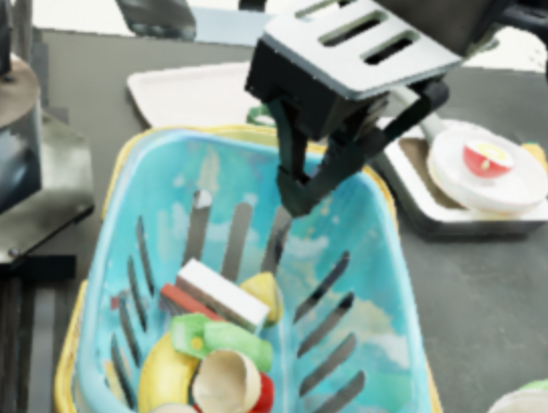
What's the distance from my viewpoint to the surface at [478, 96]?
871 millimeters

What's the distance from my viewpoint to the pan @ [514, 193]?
638 millimeters

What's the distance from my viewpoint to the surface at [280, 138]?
288 millimeters

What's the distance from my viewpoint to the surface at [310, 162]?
439 millimeters

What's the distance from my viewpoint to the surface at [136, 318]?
412 millimeters

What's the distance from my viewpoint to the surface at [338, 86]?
206 millimeters

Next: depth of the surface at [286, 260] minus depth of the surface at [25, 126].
65 millimeters

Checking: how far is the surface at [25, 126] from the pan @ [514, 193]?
466 millimeters

